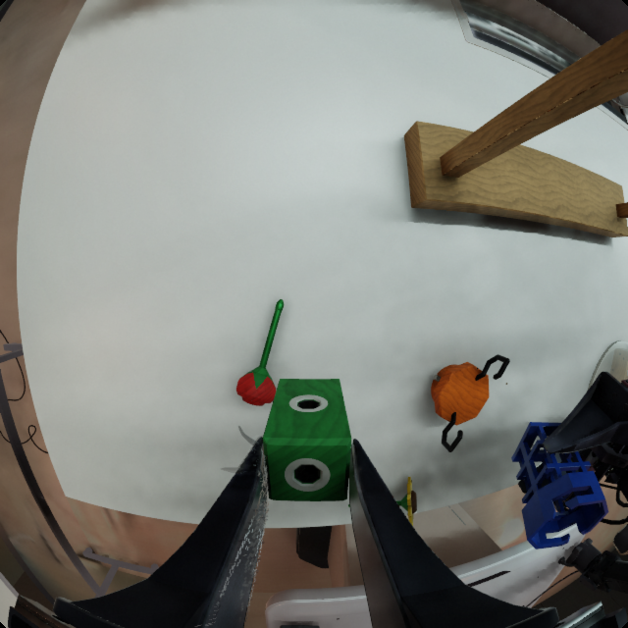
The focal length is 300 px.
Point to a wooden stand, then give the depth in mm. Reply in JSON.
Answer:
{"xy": [454, 157], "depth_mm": 183}

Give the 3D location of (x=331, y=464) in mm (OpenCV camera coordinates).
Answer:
(5, 48, 89)

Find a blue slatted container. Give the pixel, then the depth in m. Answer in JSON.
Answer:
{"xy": [543, 517], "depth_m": 0.104}

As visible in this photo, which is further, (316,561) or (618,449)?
(316,561)

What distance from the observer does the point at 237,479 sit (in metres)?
0.079

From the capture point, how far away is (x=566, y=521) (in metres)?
0.115

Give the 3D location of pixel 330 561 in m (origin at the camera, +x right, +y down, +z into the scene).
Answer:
(0.063, 0.969, 0.907)

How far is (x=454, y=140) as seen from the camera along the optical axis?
204mm

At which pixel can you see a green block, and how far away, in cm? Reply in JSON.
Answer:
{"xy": [301, 440], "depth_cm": 8.9}

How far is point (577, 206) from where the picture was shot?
0.724 ft

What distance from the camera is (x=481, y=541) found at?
51.4cm

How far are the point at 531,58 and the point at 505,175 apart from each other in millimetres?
256

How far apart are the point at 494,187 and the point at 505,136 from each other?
9.7 centimetres

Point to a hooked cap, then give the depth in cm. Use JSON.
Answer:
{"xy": [463, 397], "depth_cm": 23.0}

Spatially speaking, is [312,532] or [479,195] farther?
[312,532]

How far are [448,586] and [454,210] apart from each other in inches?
10.37

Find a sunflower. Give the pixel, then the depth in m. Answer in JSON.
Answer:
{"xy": [408, 504], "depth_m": 0.229}

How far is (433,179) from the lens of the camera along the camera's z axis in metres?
0.206

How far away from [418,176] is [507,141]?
0.088 m

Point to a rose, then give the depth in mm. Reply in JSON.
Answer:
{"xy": [262, 386], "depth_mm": 216}

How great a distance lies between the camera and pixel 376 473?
8.2cm

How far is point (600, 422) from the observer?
0.453 feet

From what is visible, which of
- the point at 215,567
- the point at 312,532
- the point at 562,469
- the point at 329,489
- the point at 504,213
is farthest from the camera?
the point at 312,532
